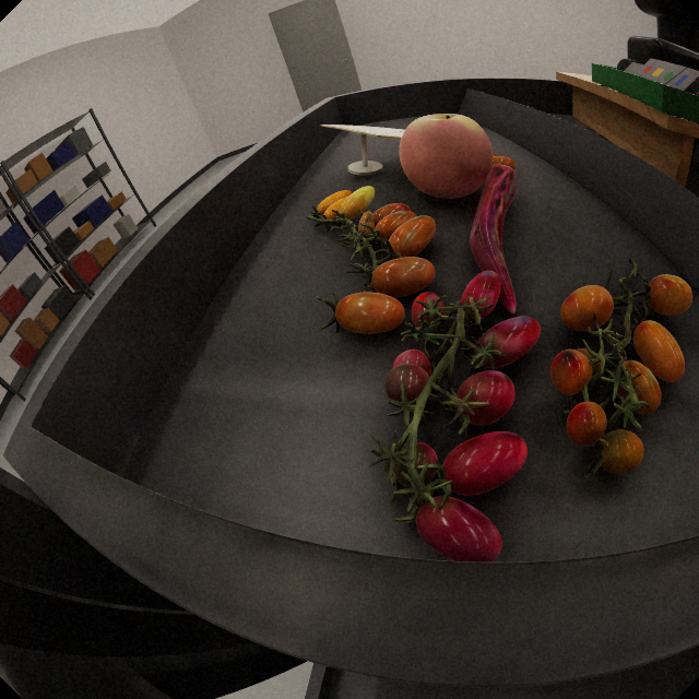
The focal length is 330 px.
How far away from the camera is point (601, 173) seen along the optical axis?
0.21 metres

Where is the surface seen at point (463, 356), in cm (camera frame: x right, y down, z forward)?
(5.7, 0.4, 15.9)

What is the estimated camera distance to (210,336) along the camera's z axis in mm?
223

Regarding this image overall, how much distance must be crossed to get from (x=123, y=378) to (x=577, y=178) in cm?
42.0

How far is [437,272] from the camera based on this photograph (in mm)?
205

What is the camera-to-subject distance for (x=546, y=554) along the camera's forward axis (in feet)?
0.30

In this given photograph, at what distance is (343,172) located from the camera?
373 millimetres

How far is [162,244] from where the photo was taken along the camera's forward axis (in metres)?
0.20

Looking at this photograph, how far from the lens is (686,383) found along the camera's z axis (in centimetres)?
10.7

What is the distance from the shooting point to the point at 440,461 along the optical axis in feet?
0.42

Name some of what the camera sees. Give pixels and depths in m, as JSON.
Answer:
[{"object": "pink fruit", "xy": [438, 169], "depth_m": 0.225}, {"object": "red chili pepper", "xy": [487, 253], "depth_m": 0.180}, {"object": "green tray", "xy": [599, 71], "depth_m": 0.239}]

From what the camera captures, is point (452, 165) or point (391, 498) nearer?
point (391, 498)

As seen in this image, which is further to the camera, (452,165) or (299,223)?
(299,223)

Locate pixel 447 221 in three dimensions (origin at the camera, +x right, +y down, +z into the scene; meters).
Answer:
(0.078, -0.103, 0.243)

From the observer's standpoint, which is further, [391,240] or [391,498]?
[391,240]

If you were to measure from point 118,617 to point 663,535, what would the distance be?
10.42 inches

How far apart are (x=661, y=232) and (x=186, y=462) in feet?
1.19

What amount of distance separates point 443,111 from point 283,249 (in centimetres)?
49.1
